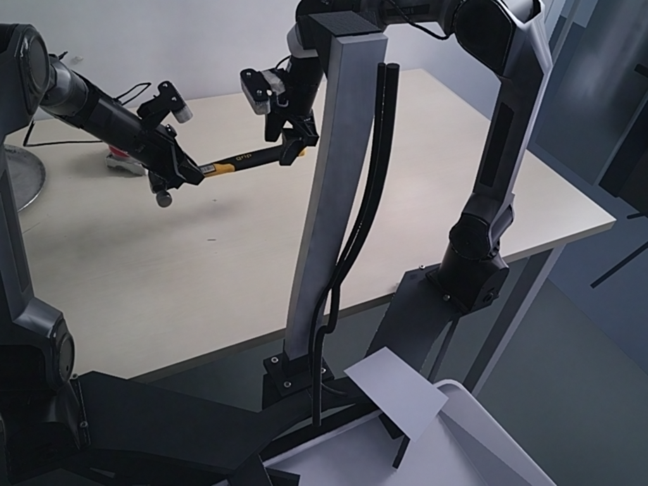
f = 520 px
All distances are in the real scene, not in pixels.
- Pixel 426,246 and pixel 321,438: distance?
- Approx. 41.6 cm.
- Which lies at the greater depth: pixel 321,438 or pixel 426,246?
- Pixel 426,246.
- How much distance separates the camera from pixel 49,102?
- Approx. 59.6 cm.
